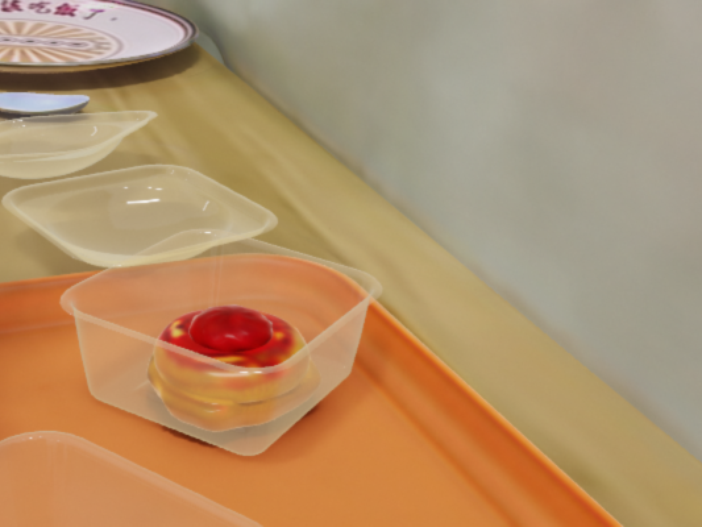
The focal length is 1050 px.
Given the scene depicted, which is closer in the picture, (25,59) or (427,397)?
(427,397)

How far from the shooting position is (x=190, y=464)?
263 mm

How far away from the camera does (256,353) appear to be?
0.275m

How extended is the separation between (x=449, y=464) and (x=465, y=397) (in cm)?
2.0

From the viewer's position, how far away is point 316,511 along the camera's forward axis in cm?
25.0

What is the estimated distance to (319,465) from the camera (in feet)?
0.874

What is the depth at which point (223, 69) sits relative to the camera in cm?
62.8

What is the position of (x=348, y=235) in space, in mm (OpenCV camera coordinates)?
(-1, -11, 412)

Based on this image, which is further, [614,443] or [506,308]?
[506,308]

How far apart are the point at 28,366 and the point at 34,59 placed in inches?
13.39

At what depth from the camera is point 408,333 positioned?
0.311 metres

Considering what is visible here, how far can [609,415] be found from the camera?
0.304m

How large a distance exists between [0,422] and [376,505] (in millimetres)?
100

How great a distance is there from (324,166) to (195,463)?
0.241 m

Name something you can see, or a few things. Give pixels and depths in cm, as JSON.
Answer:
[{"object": "light blue plastic spoon", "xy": [58, 104], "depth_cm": 52.1}, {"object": "clear container lid", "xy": [58, 154], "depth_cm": 39.3}, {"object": "clear plastic dessert box", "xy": [274, 285], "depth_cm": 31.6}]

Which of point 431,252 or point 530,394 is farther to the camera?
point 431,252

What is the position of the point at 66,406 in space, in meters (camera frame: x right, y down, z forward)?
(-0.076, 0.038, 0.282)

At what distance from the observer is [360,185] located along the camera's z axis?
46.5cm
